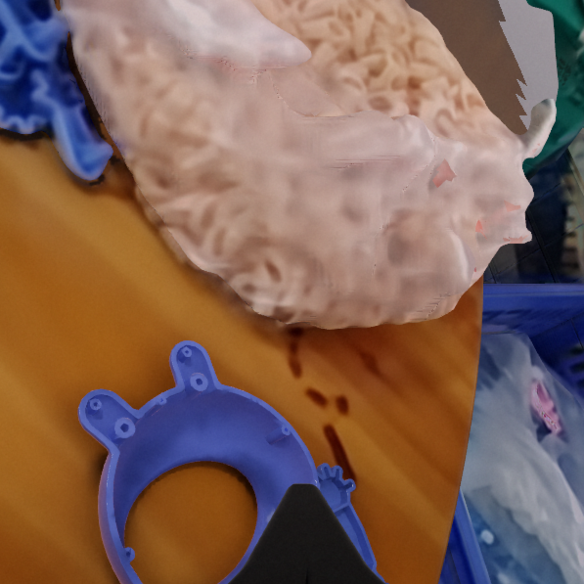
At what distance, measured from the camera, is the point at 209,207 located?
21.4 cm

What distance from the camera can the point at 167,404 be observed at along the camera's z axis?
0.609 feet

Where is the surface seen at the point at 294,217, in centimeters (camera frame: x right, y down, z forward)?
(0.1, -2.4, 21.7)

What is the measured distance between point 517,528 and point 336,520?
892 millimetres

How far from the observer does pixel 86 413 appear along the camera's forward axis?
16.8 centimetres

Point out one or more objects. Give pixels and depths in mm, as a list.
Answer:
- blue toy body shell [149,435]: 188 mm

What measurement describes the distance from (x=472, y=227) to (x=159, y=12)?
14.0 centimetres

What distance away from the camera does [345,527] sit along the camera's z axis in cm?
21.8

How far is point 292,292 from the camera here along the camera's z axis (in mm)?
226

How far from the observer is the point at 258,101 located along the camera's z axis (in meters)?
0.219

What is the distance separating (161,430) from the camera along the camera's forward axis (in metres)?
0.191

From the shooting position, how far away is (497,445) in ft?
2.991

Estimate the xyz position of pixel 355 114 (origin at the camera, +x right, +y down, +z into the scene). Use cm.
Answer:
(2.0, -5.6, 21.6)

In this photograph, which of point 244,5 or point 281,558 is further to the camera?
point 244,5

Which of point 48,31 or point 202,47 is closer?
point 202,47

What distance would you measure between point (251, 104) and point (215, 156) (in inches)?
0.93

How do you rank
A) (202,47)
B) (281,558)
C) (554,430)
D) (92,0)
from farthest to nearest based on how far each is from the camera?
(554,430) → (92,0) → (202,47) → (281,558)

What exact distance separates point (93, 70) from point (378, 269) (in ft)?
0.363
